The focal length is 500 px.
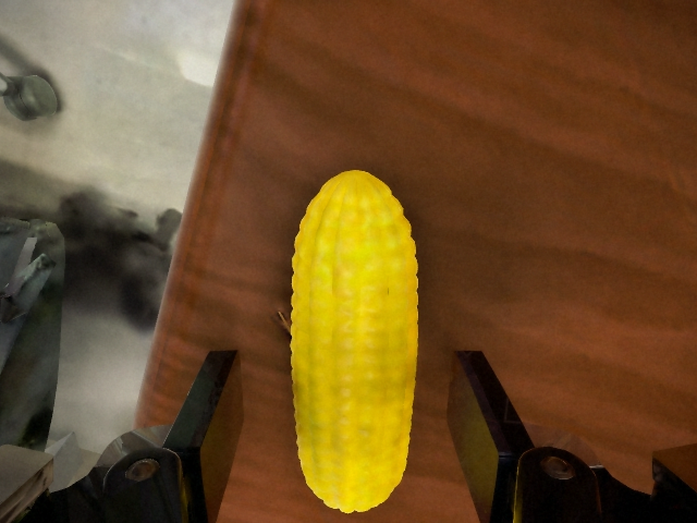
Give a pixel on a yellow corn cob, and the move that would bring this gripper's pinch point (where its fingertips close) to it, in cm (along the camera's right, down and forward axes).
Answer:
(358,454), offset (0.3, 1.5, -1.5)

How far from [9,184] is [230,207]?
0.967m

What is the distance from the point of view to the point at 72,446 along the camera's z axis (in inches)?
41.84

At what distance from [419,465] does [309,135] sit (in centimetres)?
10.4

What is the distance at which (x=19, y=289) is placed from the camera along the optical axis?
647 millimetres

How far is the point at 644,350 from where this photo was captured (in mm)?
140

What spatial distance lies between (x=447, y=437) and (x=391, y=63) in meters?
0.106

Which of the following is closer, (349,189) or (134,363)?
(349,189)

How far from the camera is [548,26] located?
0.111 meters

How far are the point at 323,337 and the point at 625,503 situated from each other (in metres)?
0.060

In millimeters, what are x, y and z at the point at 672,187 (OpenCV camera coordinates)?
(80, -18, 124)

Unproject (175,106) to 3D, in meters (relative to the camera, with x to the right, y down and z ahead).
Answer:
(-0.295, -0.266, 0.846)

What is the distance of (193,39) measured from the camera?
2.658 feet

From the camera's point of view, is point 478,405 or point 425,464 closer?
point 478,405

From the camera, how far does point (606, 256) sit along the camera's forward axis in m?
0.130

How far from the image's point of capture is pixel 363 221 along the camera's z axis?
9.9 centimetres

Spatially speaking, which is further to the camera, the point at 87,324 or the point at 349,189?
the point at 87,324

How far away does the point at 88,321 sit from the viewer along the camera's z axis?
98.5 cm
